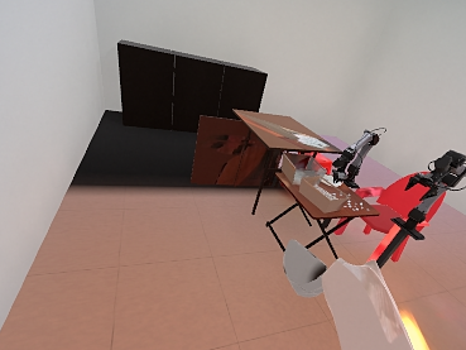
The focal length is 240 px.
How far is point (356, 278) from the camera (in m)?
1.250
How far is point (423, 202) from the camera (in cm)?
146.0
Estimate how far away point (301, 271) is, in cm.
137.9
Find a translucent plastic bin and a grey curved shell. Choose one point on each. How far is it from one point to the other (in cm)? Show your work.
Translucent plastic bin: pixel (307, 187), depth ≈ 162.0 cm
Grey curved shell: pixel (307, 278), depth ≈ 135.7 cm
Offset across the image ≈ 55.2 cm
Depth offset = 162.0 - 135.7 = 26.3 cm
Straight-line distance = √(offset across the image² + depth offset²) = √(55.2² + 26.3²) = 61.1 cm
